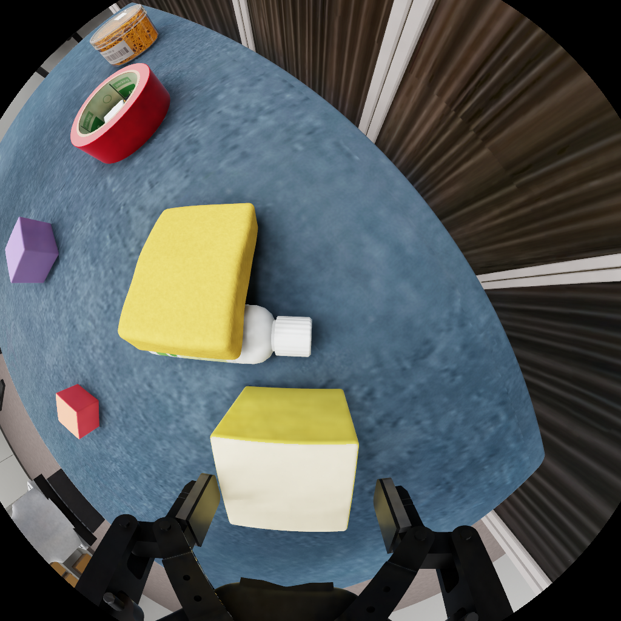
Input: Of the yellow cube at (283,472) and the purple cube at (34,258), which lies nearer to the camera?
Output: the yellow cube
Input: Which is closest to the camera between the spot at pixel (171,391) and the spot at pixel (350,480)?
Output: the spot at pixel (350,480)
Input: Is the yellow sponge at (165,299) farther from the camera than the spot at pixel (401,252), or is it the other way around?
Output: the spot at pixel (401,252)
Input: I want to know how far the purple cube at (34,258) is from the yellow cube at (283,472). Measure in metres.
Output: approx. 0.302 m
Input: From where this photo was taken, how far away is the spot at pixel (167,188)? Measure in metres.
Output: approx. 0.167 m
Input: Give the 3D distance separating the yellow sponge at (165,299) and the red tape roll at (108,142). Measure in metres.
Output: approx. 0.173 m
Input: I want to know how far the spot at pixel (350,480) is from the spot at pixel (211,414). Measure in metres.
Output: approx. 0.124 m
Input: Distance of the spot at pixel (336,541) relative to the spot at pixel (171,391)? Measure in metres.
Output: approx. 0.232 m
